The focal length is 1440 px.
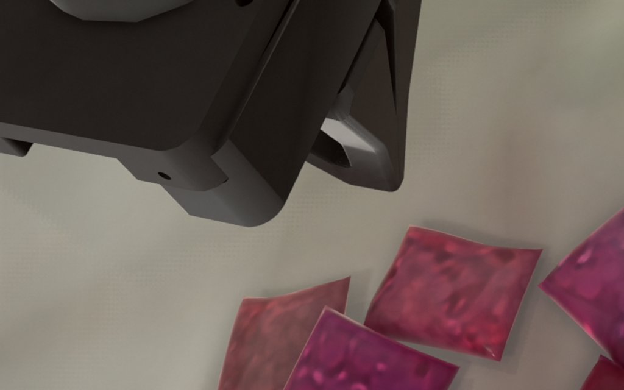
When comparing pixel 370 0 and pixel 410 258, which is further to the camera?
pixel 410 258

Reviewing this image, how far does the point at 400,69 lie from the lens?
0.29m

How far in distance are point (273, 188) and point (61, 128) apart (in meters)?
0.04

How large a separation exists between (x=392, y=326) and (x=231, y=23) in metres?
0.17

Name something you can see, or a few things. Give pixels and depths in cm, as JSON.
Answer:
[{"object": "red packet", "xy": [459, 274], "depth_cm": 38.1}]

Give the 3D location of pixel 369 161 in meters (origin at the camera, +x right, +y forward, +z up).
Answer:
(0.013, 0.316, 0.007)

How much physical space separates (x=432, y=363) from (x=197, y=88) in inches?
6.22

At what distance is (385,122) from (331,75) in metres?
0.04

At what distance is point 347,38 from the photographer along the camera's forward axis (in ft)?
0.86

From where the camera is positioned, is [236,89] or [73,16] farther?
[73,16]

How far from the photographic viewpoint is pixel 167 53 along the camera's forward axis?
0.24 metres

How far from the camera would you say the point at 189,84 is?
237 millimetres

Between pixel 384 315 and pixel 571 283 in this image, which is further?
pixel 384 315

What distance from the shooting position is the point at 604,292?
347mm

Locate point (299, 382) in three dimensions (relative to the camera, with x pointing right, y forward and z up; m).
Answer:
(-0.003, 0.378, -0.049)

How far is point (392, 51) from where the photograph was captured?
28.4 centimetres

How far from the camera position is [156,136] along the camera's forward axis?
23.3 centimetres

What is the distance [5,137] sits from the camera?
0.26 meters
